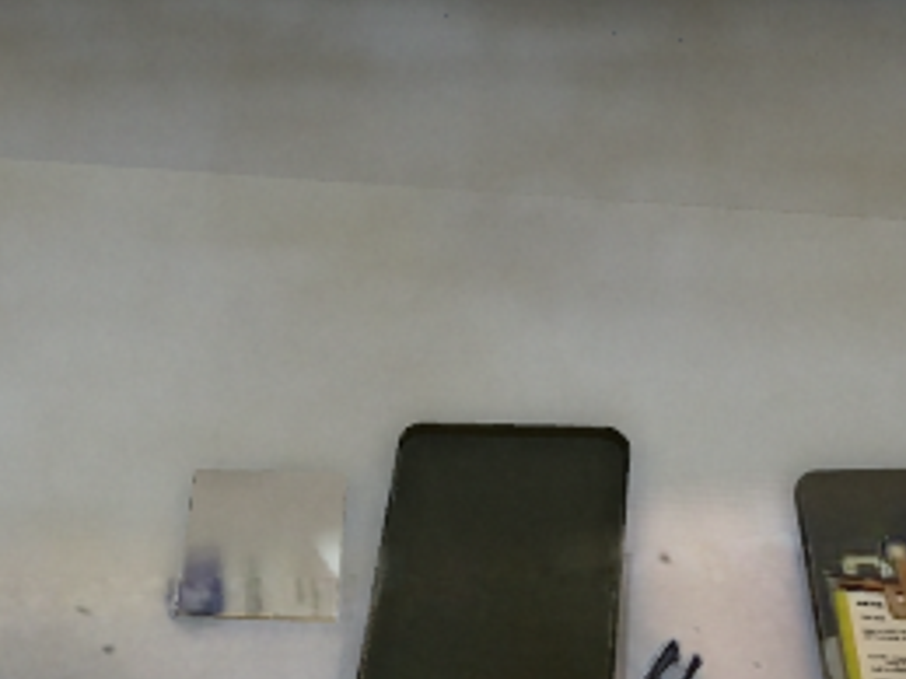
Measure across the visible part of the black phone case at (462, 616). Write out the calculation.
True size ≈ 7.8 cm
Endpoints: (368, 610), (618, 628)
Size in the image = √((618 - 368)² + (628 - 610)²) = 251 px
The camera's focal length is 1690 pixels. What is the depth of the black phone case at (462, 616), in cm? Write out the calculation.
Distance = focal length · true size / size in the image = 1690 · 7.8 / 251 = 52.5 cm
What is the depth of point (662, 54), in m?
0.697
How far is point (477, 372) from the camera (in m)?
0.597
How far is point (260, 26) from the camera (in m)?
0.720
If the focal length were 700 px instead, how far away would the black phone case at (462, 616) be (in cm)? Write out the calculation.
Distance = focal length · true size / size in the image = 700 · 7.8 / 251 = 21.8 cm
